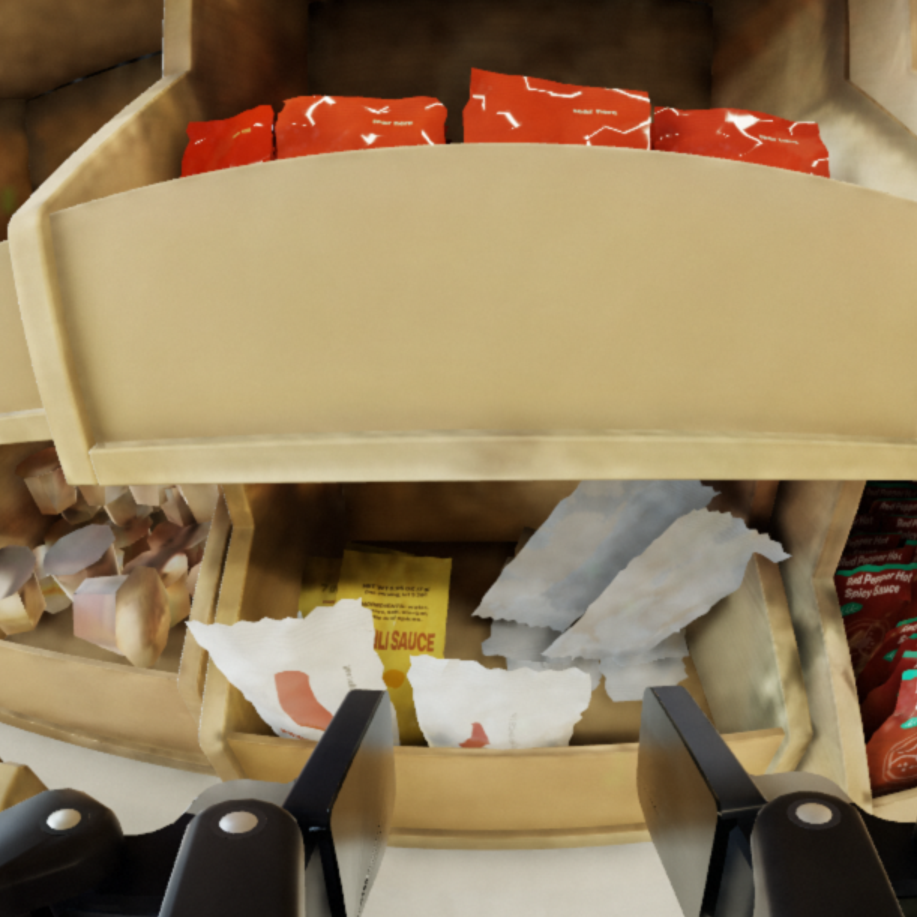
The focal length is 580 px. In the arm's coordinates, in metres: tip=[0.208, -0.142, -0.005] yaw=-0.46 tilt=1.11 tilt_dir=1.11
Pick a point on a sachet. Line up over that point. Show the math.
Sachet: pixel (472, 715)
Going straight down, the gripper lands at: (511, 904)
Error right in the picture ≈ -0.009 m
Error up in the picture ≈ 0.020 m
Picture right, in the arm's axes = (cos(yaw), sin(yaw)) = (cos(-0.46), sin(-0.46)) = (0.896, -0.444)
Picture up, in the arm's axes = (-sin(yaw), cos(yaw)) = (0.444, 0.896)
Move = error right × picture right + error up × picture up = -0.009 × (0.896, -0.444) + 0.020 × (0.444, 0.896) = (0.001, 0.022) m
Goal = tip + move = (0.208, -0.142) + (0.001, 0.022) = (0.209, -0.120) m
Length of the move = √(0.001² + 0.022²) = 0.022 m
Lined up to begin with (within 0.02 m)? 0.022 ≥ 0.02, so no
